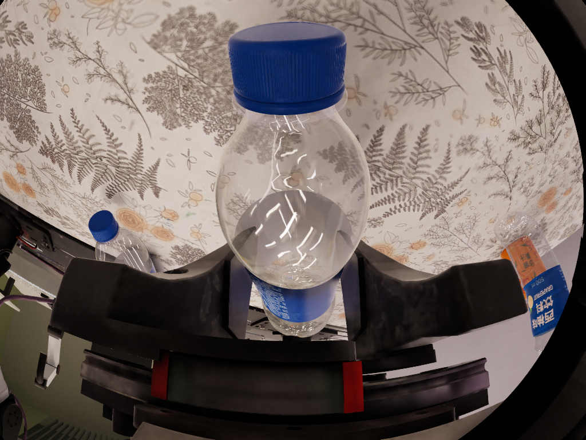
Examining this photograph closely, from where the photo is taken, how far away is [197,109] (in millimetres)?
154

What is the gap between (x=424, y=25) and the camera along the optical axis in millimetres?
106

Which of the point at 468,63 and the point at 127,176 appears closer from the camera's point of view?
the point at 468,63

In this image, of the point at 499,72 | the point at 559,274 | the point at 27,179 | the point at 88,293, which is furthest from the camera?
the point at 27,179

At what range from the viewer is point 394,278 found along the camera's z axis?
69 mm

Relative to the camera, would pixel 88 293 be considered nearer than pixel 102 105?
Yes

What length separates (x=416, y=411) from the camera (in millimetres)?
29

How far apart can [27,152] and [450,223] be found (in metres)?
0.487

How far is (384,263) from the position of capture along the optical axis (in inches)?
3.56

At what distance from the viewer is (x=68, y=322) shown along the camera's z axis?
3.0 cm

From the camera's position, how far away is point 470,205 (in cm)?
22.8

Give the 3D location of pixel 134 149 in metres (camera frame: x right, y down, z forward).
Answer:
(-0.133, -0.059, 0.174)

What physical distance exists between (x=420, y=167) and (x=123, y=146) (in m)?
0.254

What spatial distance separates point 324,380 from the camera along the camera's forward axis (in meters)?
0.030

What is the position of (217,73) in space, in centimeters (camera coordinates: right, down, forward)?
(-4.8, -9.3, 13.5)

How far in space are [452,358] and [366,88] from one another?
2.153ft

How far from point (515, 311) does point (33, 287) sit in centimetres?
102.7
